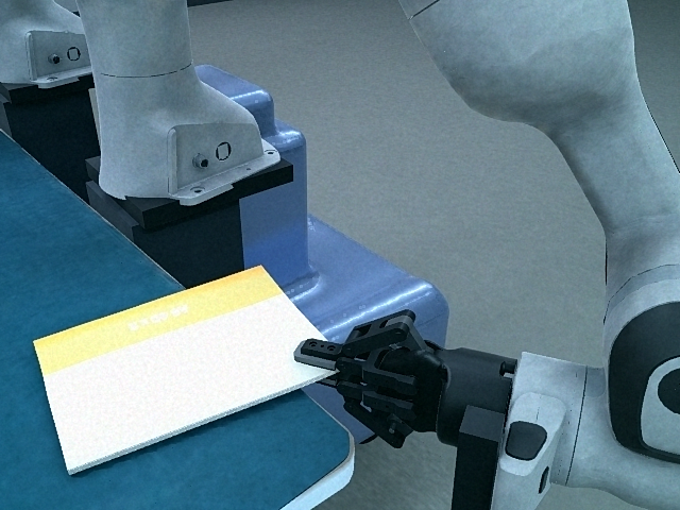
Between the spot at pixel [147, 185] and the spot at pixel [272, 215], the more distant from the lens is the spot at pixel [272, 215].
The distance from the spot at pixel [173, 169] to the spot at pixel [147, 185] is 38 millimeters.
The spot at pixel [13, 268] lies at roughly 669 millimeters from the camera.
The spot at pixel [10, 61] lies at a distance from the spot at pixel [79, 121] of about 143 millimeters.
The spot at pixel [173, 169] sits 741 millimeters from the camera.
From the lens, the spot at pixel [558, 128] is about 436 millimeters away.
